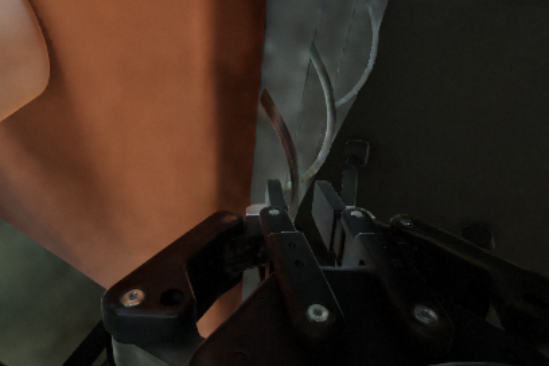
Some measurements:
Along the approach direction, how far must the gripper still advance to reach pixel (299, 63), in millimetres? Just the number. 19
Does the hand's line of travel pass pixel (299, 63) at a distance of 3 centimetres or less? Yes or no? no
